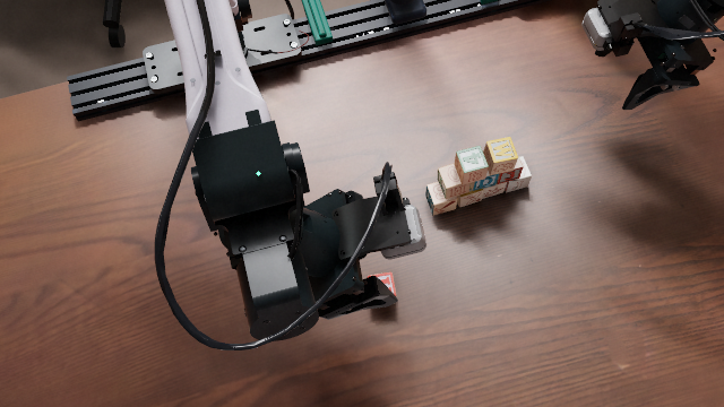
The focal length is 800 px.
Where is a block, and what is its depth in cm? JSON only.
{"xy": [470, 158], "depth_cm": 90.3}
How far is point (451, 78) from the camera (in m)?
1.057
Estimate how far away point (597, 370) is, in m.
0.889
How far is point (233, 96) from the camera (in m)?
0.603
